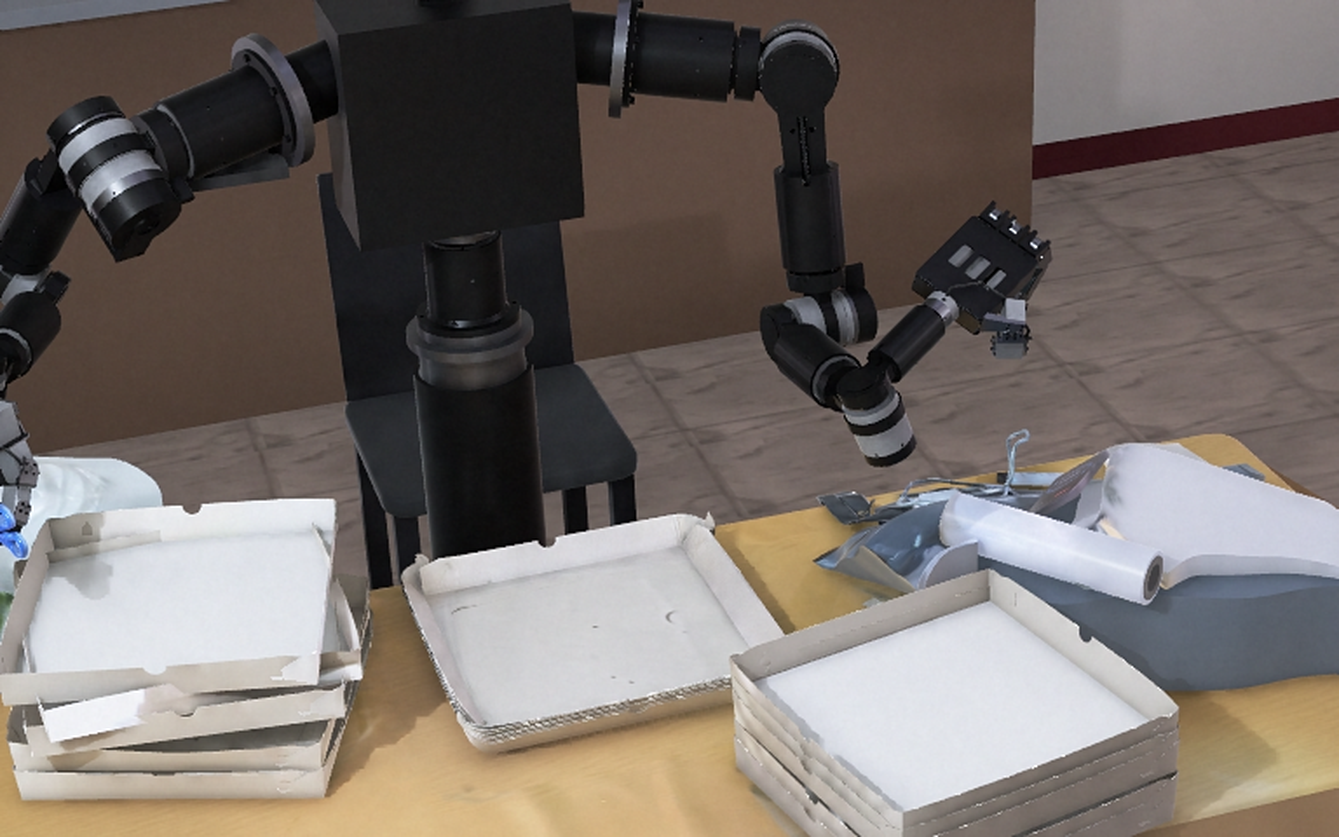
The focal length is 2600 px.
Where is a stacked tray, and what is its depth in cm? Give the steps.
Pixel: (267, 628)
Endpoints: (10, 611), (329, 589)
Span in pixels = sqrt((329 - 10)**2 + (611 - 589)**2) = 320 px
Physical span ~ 35.0 cm
Depth = focal length * physical span / span in pixels = 2600 * 35.0 / 320 = 284.4 cm
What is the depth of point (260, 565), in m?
2.989
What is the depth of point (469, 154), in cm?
317.7
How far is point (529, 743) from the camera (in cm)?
288.1
